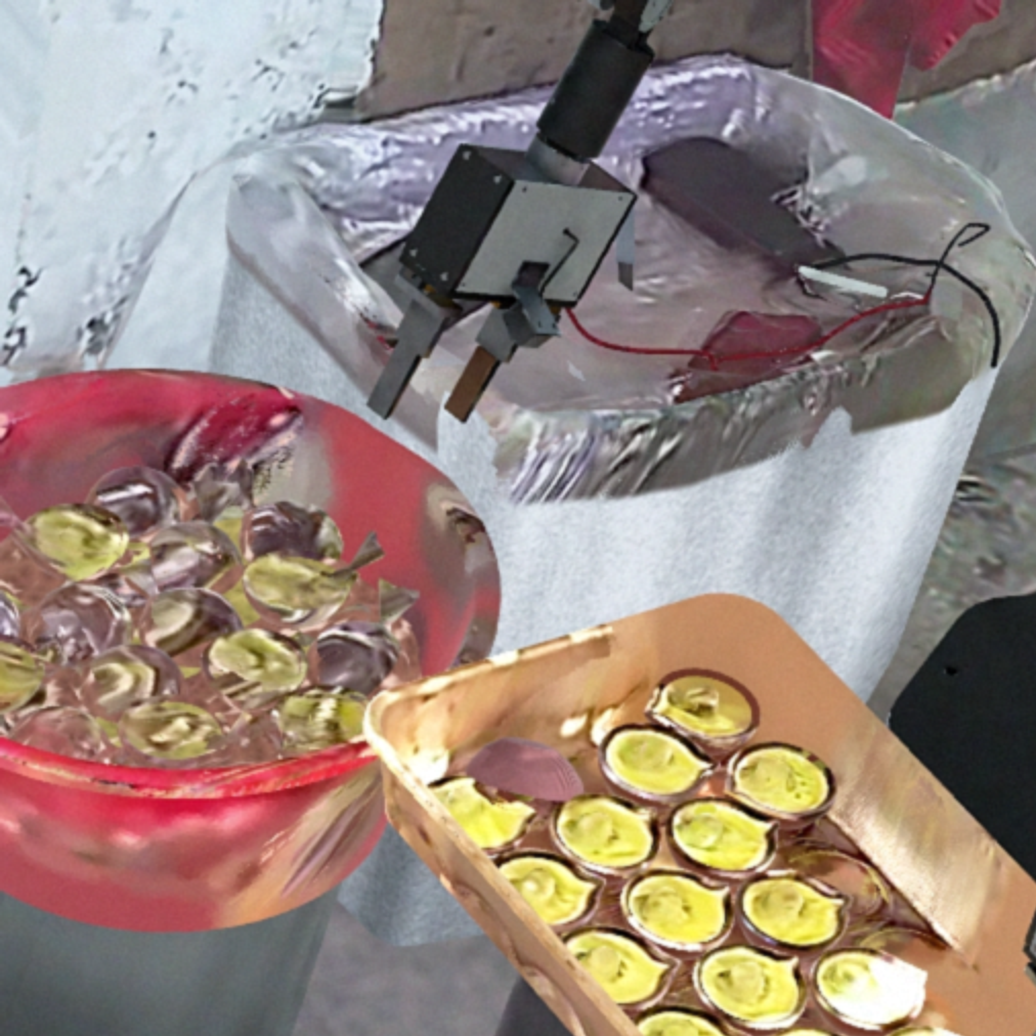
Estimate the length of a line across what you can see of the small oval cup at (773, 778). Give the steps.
Actual size ≈ 7.0 cm
Endpoints: (734, 755), (828, 810)
Apparent size = √((828 − 734)² + (810 − 755)²) = 109 px
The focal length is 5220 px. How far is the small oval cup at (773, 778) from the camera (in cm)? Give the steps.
Depth = focal length × actual size / apparent size = 5220 × 7.0 / 109 = 335.2 cm
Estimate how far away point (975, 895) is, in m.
3.21
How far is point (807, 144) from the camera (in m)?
3.76
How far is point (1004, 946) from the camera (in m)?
3.20
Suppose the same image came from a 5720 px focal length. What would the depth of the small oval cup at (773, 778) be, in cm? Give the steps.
Depth = focal length × actual size / apparent size = 5720 × 7.0 / 109 = 367.3 cm
